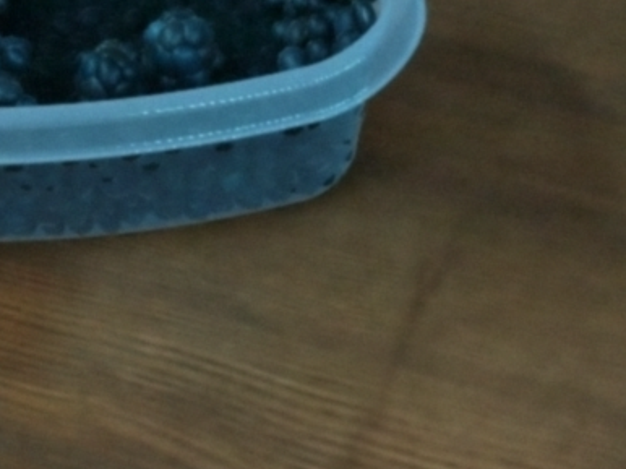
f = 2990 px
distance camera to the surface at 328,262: 32.5 in.
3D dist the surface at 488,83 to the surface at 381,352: 3.9 in.
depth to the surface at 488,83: 34.0 in.
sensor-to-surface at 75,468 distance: 31.0 in.
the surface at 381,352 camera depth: 31.8 in.
